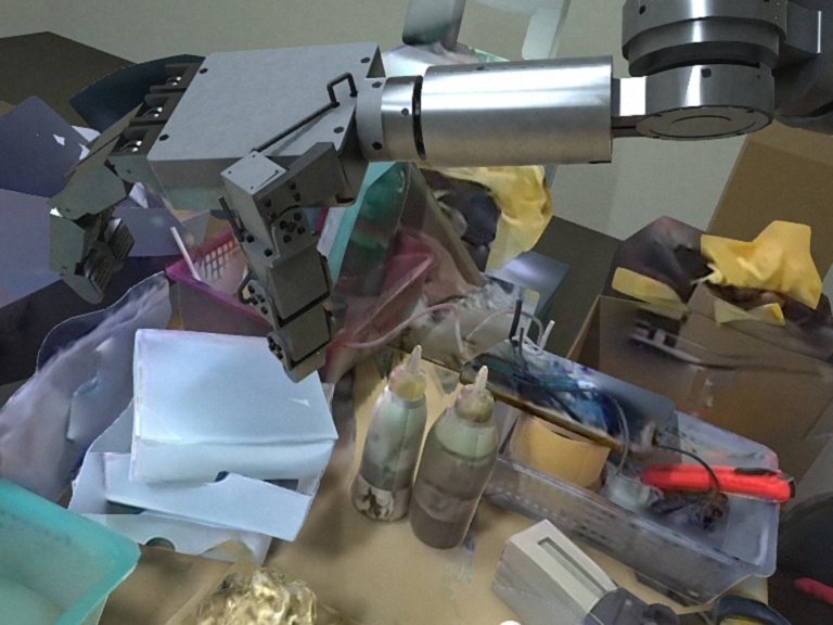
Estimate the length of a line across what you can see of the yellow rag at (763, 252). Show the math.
Actual size ≈ 14.4 cm
Opposite edges: (755, 287), (771, 222)
Size in the image = √((771 − 755)² + (287 − 222)²) = 67 px
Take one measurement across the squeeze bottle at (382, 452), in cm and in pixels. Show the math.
Actual size ≈ 4.2 cm
Opposite edges: (363, 449), (417, 460)
Size in the image = √((417 − 363)² + (460 − 449)²) = 55 px
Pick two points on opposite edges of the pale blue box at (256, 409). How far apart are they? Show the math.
Actual size ≈ 12.7 cm
Opposite edges: (134, 405), (330, 412)
Size in the image = √((330 − 134)² + (412 − 405)²) = 196 px
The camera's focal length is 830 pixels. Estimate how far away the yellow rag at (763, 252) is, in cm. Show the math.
Depth = focal length × actual size ÷ size in the image = 830 × 14.4 ÷ 67 = 178.4 cm
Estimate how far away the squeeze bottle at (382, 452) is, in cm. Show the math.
Depth = focal length × actual size ÷ size in the image = 830 × 4.2 ÷ 55 = 63.4 cm
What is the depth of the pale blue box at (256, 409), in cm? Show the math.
Depth = focal length × actual size ÷ size in the image = 830 × 12.7 ÷ 196 = 53.8 cm
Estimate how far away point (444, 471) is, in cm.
60.0
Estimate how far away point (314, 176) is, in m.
0.378
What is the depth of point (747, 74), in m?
0.357
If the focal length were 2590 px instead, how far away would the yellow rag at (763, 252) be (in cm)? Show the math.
Depth = focal length × actual size ÷ size in the image = 2590 × 14.4 ÷ 67 = 556.7 cm
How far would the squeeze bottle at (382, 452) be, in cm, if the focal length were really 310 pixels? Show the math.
Depth = focal length × actual size ÷ size in the image = 310 × 4.2 ÷ 55 = 23.7 cm
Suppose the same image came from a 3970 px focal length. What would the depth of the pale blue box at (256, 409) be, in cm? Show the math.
Depth = focal length × actual size ÷ size in the image = 3970 × 12.7 ÷ 196 = 257.2 cm
